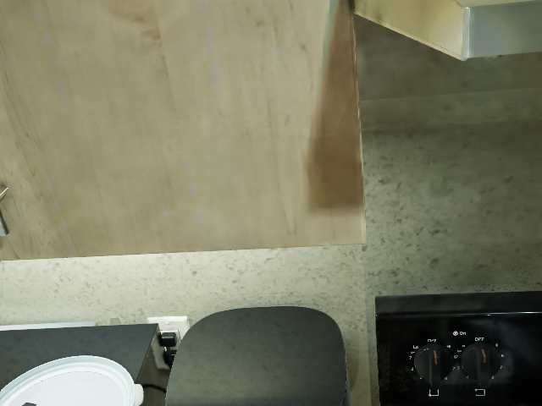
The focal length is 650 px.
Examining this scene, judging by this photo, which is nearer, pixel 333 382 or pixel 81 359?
pixel 333 382

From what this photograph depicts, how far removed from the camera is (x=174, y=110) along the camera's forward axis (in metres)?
0.590

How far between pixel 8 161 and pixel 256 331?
19.03 inches

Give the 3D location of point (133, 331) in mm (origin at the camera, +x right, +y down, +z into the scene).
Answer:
(-225, 211, 1053)

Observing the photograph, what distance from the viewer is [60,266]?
107.4 centimetres

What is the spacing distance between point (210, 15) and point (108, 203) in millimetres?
220

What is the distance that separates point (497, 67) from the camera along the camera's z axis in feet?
2.740

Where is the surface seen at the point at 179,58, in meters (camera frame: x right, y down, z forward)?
(-0.080, -0.127, 0.565)

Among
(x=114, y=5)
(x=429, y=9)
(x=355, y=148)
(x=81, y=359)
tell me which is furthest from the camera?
(x=81, y=359)

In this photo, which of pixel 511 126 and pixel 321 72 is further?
pixel 511 126

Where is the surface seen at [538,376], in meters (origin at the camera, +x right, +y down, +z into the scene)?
(0.377, 0.246, 0.910)

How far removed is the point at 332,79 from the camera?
0.560 metres

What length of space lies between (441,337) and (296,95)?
1.633 ft

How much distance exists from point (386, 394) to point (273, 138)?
520 millimetres

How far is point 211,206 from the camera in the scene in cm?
63.7

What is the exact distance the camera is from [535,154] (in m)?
0.889

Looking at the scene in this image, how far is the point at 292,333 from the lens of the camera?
97.2 cm

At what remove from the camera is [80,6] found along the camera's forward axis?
1.808ft

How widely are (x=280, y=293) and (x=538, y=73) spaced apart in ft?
1.666

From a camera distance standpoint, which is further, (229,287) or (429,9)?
(229,287)

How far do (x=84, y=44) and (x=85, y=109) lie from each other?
2.44 inches

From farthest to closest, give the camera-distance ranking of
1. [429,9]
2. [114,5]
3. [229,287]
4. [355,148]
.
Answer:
1. [229,287]
2. [355,148]
3. [114,5]
4. [429,9]

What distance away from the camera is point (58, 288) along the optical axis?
1.098m
